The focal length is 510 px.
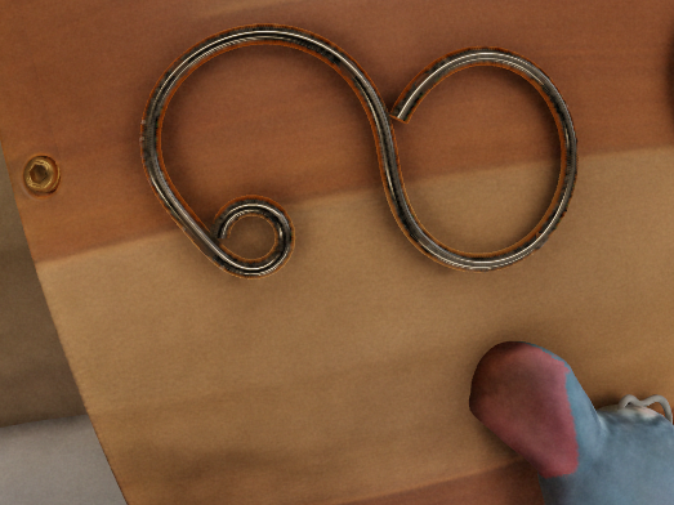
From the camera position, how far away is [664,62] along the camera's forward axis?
8.1 centimetres

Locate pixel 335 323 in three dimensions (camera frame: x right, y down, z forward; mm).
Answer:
(0, 12, 84)

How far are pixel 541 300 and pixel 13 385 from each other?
210mm

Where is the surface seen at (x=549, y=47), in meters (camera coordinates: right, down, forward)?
(0.036, -0.035, 0.078)

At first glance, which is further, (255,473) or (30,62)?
(255,473)

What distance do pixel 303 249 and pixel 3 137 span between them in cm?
5.3

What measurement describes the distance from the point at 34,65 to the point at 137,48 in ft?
0.057

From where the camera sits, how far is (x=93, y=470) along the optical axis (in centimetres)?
15.7

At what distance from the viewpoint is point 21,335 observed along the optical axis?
0.178 m

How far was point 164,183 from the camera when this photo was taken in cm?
7.2

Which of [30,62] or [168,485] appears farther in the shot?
[168,485]

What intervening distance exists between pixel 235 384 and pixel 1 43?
0.231 ft

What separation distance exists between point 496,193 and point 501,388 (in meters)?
0.033

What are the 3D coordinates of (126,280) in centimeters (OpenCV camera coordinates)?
(-3.4, 0.4, 7.8)

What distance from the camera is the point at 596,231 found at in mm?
87

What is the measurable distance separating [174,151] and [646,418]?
0.097m

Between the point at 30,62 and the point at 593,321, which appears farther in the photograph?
the point at 593,321

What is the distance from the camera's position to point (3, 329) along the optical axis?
0.576 feet

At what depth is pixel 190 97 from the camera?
7.3 cm

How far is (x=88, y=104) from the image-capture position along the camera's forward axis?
71mm

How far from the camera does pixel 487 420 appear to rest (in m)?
0.089
